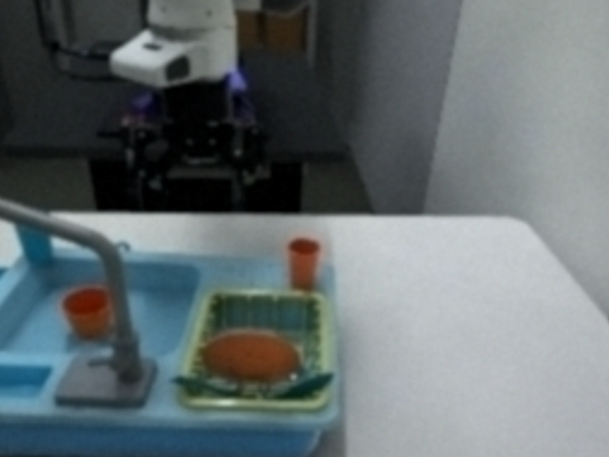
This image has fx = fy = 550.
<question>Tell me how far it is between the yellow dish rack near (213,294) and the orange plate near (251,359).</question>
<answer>roughly 14.9 cm</answer>
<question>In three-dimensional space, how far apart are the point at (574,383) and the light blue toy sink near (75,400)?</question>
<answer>roughly 58.0 cm</answer>
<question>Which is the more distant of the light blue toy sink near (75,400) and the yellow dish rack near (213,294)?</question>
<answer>the yellow dish rack</answer>
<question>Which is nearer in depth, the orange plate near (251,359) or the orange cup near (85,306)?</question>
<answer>the orange plate</answer>
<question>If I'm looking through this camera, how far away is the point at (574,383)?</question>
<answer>roughly 67.1 cm</answer>
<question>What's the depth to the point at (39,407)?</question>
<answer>roughly 51.1 cm</answer>
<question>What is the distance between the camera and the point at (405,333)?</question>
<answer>roughly 74.6 cm</answer>
